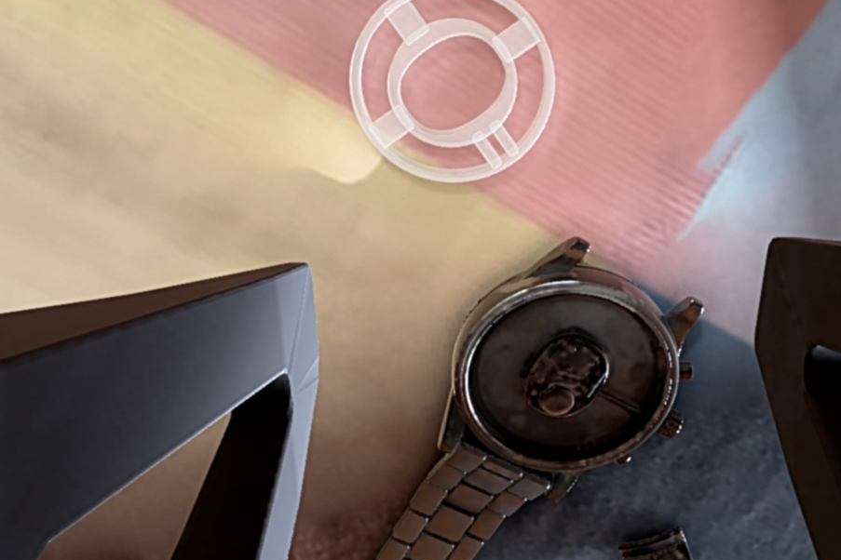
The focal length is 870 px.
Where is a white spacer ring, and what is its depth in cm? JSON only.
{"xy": [403, 19], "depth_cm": 14.8}
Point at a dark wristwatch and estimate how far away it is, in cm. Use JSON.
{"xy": [564, 345], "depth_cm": 16.7}
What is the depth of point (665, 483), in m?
0.193
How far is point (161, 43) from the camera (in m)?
0.152
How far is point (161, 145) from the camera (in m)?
0.160
